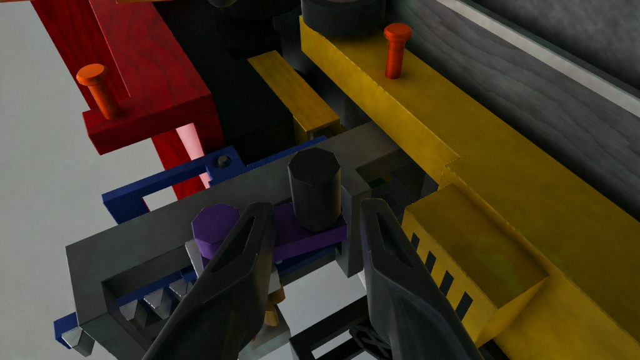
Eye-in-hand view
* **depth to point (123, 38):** 14.9 cm
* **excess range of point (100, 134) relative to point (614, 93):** 2.4 cm
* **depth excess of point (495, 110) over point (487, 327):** 3.4 cm
